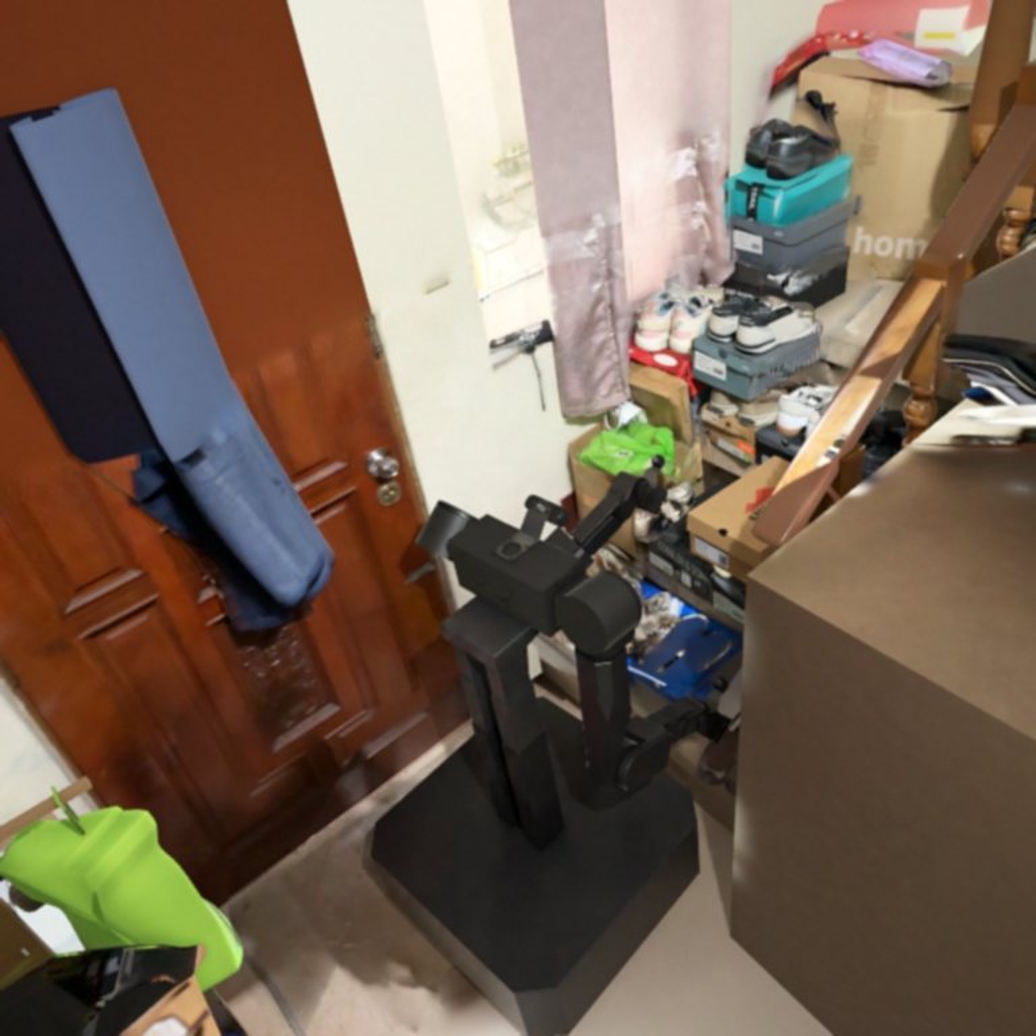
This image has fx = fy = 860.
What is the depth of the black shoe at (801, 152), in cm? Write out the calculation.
True size ≈ 12.0 cm
Edges: (794, 126), (806, 172)
Size in the image = √((806 - 794)² + (172 - 126)²) = 48 px
Depth = focal length · true size / size in the image = 860 · 12.0 / 48 = 215.0 cm
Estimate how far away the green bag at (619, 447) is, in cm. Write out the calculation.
True size ≈ 23.6 cm
Edges: (586, 446), (674, 450)
Size in the image = √((674 - 586)² + (450 - 446)²) = 88 px
Depth = focal length · true size / size in the image = 860 · 23.6 / 88 = 230.6 cm
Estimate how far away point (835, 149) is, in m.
2.263
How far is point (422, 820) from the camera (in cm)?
207.9
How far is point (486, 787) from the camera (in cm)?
212.8
